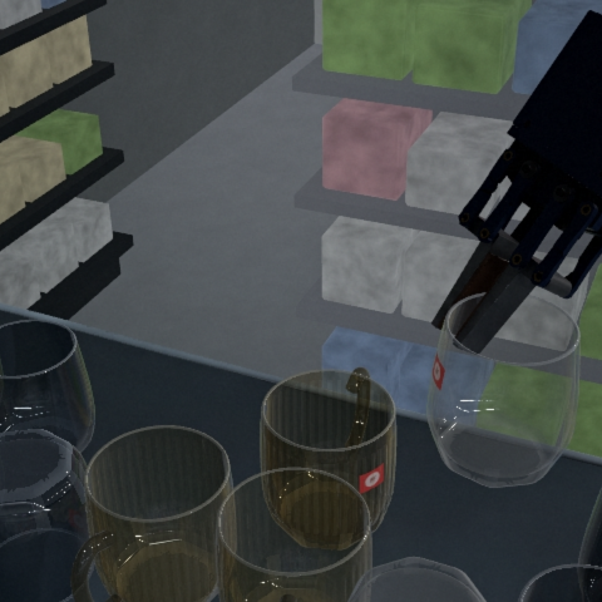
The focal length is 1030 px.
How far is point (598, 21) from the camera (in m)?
0.57
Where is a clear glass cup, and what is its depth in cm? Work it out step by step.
Pixel: (522, 398)
Edges: (430, 383), (577, 398)
Span in the image = sqrt((577 - 430)**2 + (398 - 383)**2) = 148 px
Real span ~ 8.2 cm
Distance = focal length * real span / span in the image = 1030 * 8.2 / 148 = 57.1 cm
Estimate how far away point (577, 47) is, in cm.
57.3
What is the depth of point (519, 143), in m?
0.60
